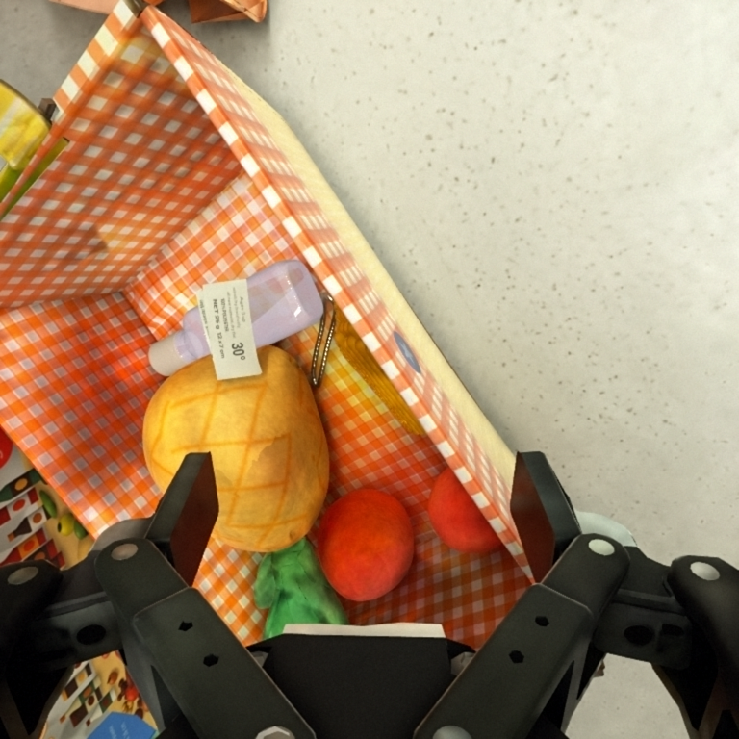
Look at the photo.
Prompt: Tell me how far into the scene point [275, 364] sits, measured from the camera. (in inches)
Response: Its depth is about 10.8 inches.

Prompt: Tell me how far into the scene the red toy fruit at [369, 570] sits, measured from the camera. (in inches)
Response: Maybe 10.7 inches.

Prompt: Is point [26, 435] set back farther from the camera than point [433, 655]? (Y/N)
Response: Y

Prompt: Which of point [407, 265] and point [620, 175] is at the front, depth-wise?
Response: Point [620, 175] sits closer.

Prompt: Work out how far point [478, 518] is from the camera's viewpoint. (in inches)
Response: Around 10.3 inches.

